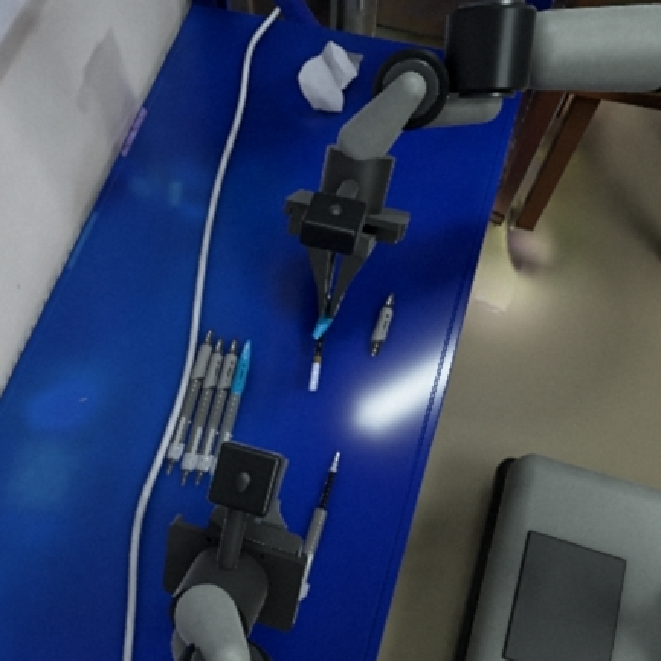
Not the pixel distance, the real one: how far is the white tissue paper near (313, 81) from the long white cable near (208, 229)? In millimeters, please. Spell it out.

One hundred ninety-eight millimetres

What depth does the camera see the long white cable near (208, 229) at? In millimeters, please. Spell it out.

Six hundred eighty-five millimetres

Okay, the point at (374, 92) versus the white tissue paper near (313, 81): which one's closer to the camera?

The point at (374, 92)

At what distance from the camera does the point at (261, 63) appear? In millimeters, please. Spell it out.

Seven hundred ninety millimetres

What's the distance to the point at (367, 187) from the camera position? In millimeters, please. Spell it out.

Five hundred fifty-eight millimetres

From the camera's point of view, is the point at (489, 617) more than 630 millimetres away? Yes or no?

Yes

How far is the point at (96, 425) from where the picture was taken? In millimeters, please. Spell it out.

Five hundred ninety-eight millimetres

